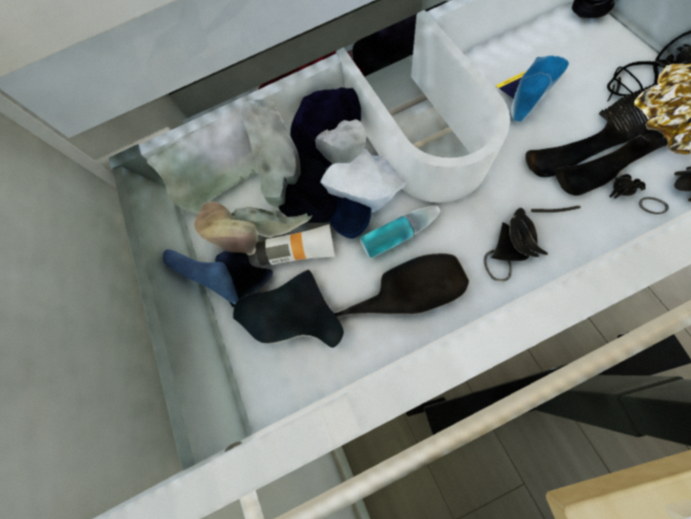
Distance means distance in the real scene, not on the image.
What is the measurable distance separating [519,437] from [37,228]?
3.325ft

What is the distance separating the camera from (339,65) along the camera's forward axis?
0.363m

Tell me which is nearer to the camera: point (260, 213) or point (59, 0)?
point (59, 0)

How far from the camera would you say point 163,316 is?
11.54 inches

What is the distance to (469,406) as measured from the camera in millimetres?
748

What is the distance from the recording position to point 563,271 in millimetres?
319

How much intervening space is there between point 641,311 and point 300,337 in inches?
40.23

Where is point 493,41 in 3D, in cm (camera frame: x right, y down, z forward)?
(20.7, -30.6, 42.8)

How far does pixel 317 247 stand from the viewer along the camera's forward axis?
0.340m

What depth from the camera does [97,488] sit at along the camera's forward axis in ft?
0.703

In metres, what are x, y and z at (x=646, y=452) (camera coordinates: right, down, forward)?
(0.742, 0.475, 0.748)

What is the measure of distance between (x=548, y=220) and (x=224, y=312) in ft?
1.237

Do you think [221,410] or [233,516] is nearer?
[221,410]

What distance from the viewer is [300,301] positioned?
31.7 centimetres

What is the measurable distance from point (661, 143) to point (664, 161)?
0.066 ft

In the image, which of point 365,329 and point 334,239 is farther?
point 334,239

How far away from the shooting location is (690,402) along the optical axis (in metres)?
0.342

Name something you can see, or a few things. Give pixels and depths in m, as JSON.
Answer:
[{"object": "black hairbrush", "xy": [438, 279], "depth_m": 0.308}]
